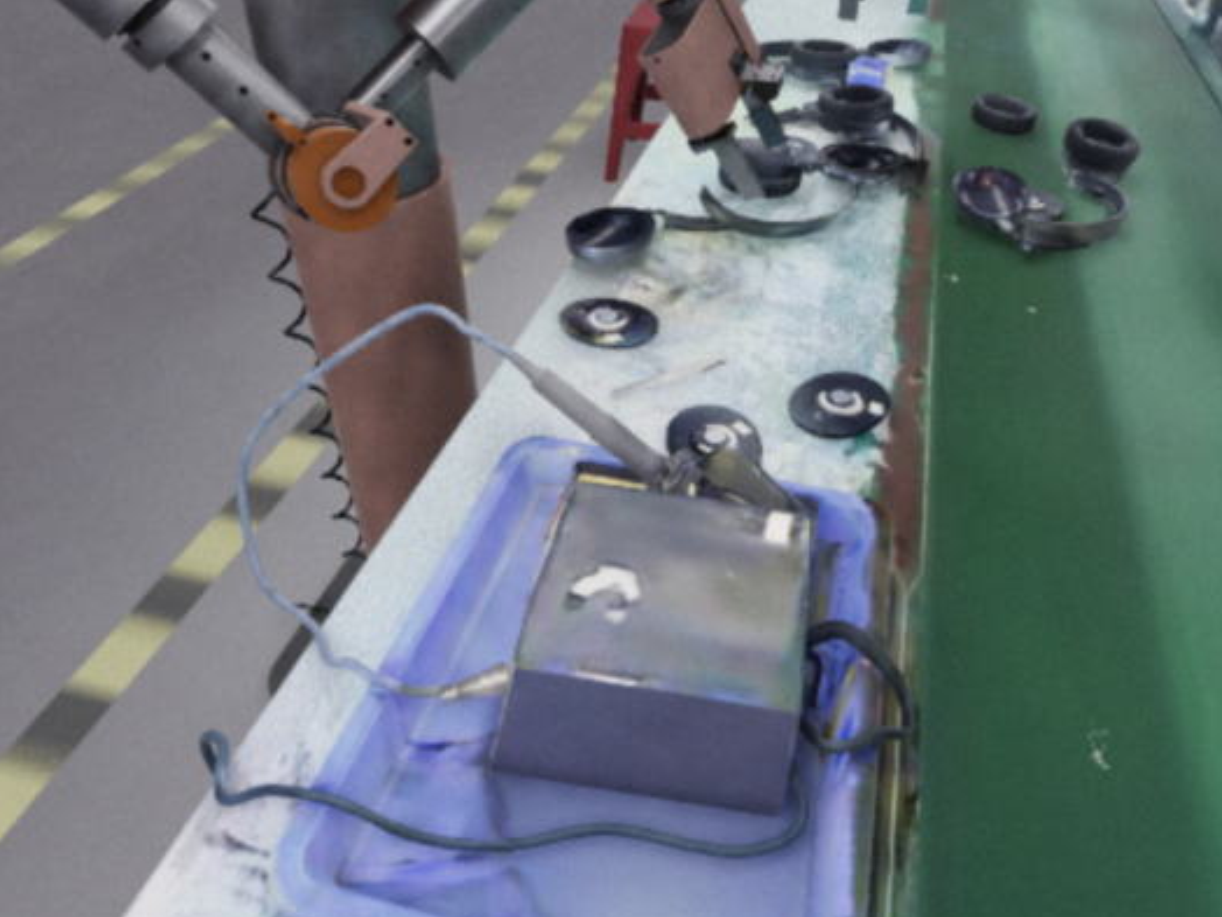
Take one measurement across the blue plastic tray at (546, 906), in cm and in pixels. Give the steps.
Physical span ~ 29.2 cm
Opposite edges: (268, 862), (867, 904)
Apparent span = sqrt((867 - 268)**2 + (904 - 862)**2) = 600 px
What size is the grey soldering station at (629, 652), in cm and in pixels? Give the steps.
Physical span ~ 16.9 cm
Opposite edges: (607, 790), (656, 490)
Apparent span = sqrt((656 - 607)**2 + (790 - 490)**2) = 304 px
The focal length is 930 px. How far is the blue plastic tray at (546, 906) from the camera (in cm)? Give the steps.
Distance from the camera = focal length * physical span / apparent span = 930 * 29.2 / 600 = 45.3 cm
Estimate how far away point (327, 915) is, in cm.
43.7
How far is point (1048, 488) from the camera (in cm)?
73.7
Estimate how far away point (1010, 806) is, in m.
0.527
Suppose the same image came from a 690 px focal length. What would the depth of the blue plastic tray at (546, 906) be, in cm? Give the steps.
Distance from the camera = focal length * physical span / apparent span = 690 * 29.2 / 600 = 33.6 cm
